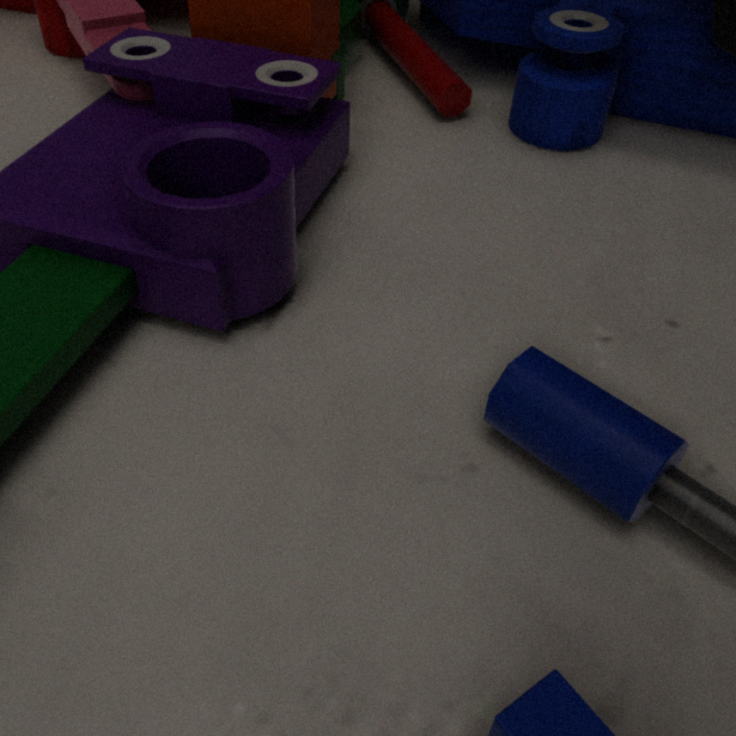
distance camera the pin at pixel 578,440
[A] 5.4 cm
[B] 12.5 cm
[C] 8.2 cm
[B] 12.5 cm
Please verify whether the lens is less than 7 cm from pixel 125,279.
[A] No
[B] Yes
[A] No
depth of the purple block at pixel 191,236
[A] 8.0 cm
[B] 14.1 cm
[B] 14.1 cm
Compute the norm of the vector from the pin at pixel 578,440 to the red rod at pixel 429,76.
[A] 21.1 cm
[B] 30.4 cm
[C] 14.6 cm
[C] 14.6 cm
Taking depth into account, what's the distance between pixel 561,106 and the purple block at pixel 191,236?
[A] 34.2 cm
[B] 20.3 cm
[C] 57.5 cm
[D] 12.1 cm
[D] 12.1 cm
